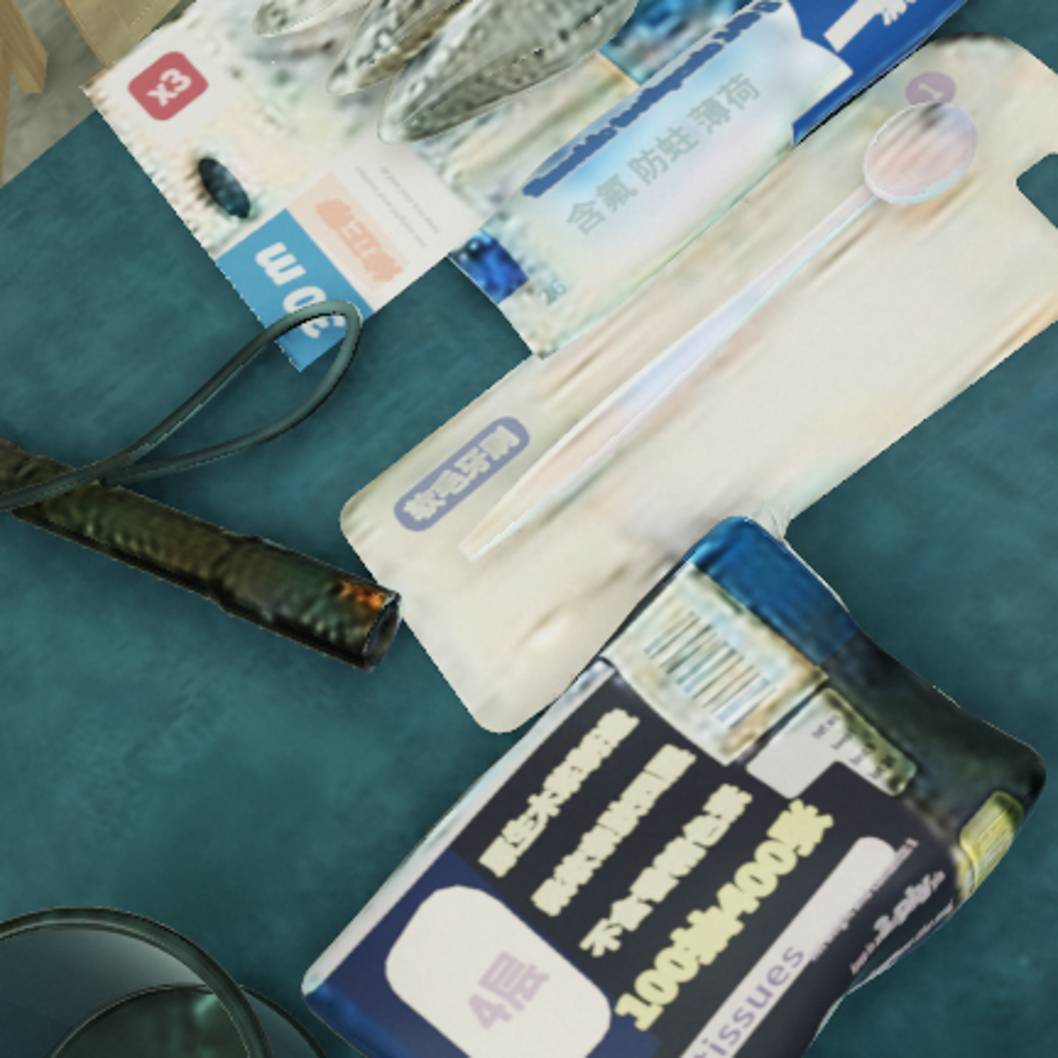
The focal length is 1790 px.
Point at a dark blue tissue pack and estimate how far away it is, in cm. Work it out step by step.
Pixel: (731, 912)
Edges: (526, 732), (822, 1028)
Size in the image = √((822 − 526)² + (1028 − 732)²) = 419 px
True size ≈ 9.2 cm
Depth = focal length × true size ÷ size in the image = 1790 × 9.2 ÷ 419 = 39.3 cm
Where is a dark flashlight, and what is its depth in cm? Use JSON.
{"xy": [211, 564], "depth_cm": 46.9}
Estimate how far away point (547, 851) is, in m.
0.405
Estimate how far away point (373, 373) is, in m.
0.504
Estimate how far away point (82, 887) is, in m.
0.469
